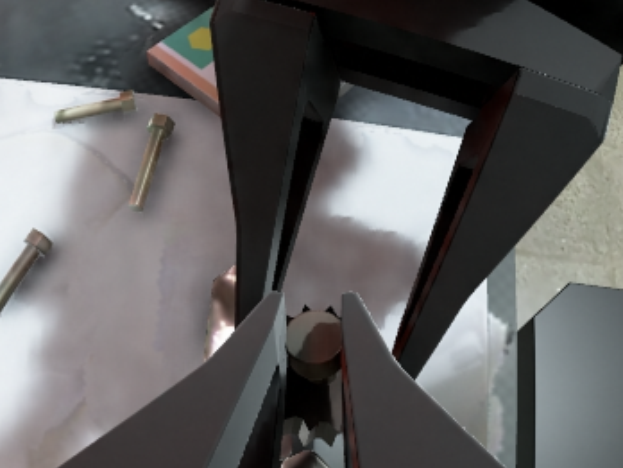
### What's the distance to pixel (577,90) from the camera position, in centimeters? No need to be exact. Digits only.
10

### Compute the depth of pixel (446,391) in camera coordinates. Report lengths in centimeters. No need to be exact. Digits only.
18

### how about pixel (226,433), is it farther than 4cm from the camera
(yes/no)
yes

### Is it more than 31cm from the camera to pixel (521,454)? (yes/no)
yes

